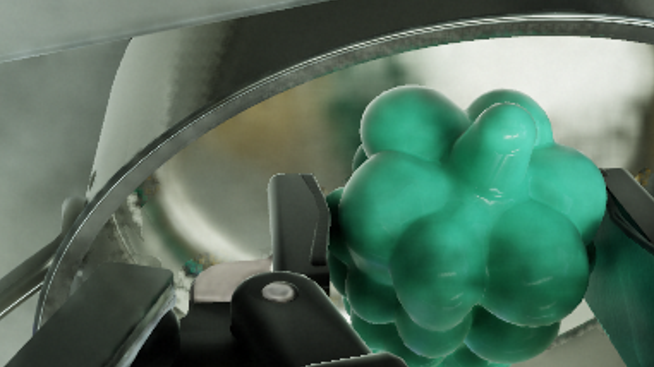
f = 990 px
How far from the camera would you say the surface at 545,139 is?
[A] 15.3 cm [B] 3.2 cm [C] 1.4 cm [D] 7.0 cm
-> [A]
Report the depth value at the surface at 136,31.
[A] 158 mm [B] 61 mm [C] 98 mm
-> [C]
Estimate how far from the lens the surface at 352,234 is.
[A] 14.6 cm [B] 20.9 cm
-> [A]
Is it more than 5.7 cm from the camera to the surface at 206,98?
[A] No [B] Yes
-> [B]
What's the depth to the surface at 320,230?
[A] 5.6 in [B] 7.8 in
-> [A]
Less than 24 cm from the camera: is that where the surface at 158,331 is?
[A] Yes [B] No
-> [A]
